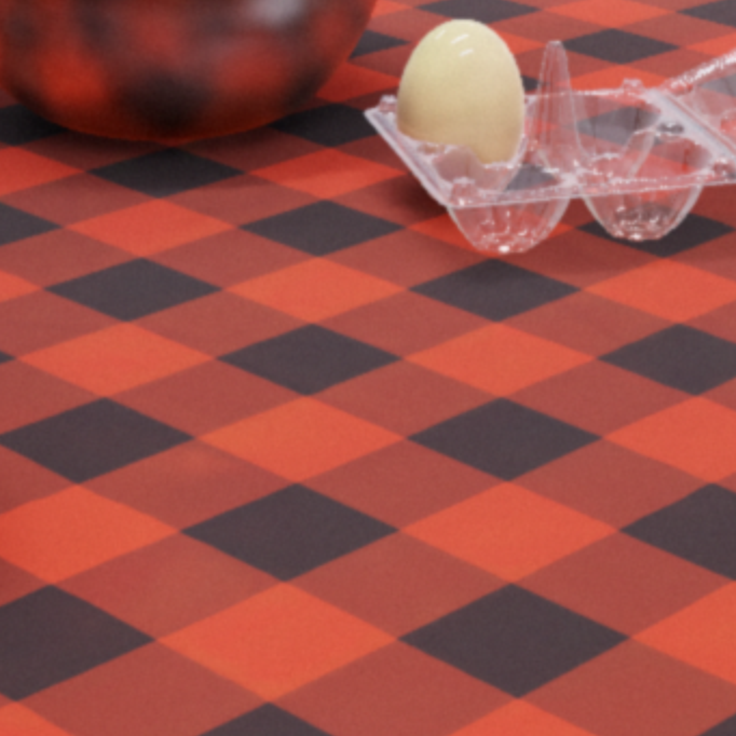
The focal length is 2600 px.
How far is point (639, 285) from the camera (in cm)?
84.3
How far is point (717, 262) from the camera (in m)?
0.866
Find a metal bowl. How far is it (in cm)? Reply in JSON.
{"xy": [188, 76], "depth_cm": 91.6}
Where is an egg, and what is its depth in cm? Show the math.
Location: (447, 74)
Endpoints: (405, 66), (523, 108)
Size in the image = sqrt((523 - 405)^2 + (108 - 66)^2) = 125 px
Physical size ≈ 4.2 cm
Distance = focal length * physical size / size in the image = 2600 * 4.2 / 125 = 87.4 cm
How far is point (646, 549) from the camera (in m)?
0.670
